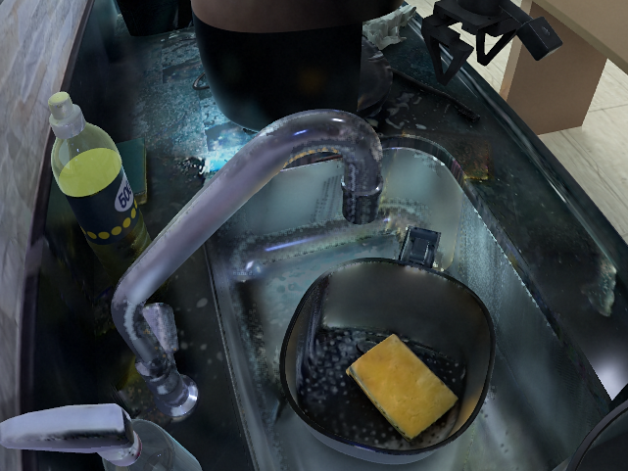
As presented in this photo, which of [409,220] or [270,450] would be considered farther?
[409,220]

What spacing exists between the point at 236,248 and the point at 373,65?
323mm

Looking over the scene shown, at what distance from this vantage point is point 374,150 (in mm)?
236

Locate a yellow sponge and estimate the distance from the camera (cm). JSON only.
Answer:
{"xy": [410, 408], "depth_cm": 51.4}

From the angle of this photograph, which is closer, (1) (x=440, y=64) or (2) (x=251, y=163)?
(2) (x=251, y=163)

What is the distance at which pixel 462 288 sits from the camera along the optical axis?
517mm

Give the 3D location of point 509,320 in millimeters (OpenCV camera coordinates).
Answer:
(224, 102, 523)

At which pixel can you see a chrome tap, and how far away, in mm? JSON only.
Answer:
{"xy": [275, 148], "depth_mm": 217}

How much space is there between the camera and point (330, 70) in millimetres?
520

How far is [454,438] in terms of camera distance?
415mm

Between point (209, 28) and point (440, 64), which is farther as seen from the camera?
point (440, 64)

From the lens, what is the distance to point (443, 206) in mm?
632

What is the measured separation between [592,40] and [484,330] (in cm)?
98.7

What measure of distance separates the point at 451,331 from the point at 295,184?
27.4cm

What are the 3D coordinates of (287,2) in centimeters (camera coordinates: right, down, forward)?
(-3.0, -23.4, 44.8)

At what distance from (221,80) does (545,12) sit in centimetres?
137.5

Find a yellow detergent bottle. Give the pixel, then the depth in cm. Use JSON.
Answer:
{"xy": [121, 242], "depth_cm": 38.7}

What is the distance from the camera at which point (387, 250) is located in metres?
0.689

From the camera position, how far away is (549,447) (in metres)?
0.472

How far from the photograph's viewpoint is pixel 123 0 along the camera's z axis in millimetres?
748
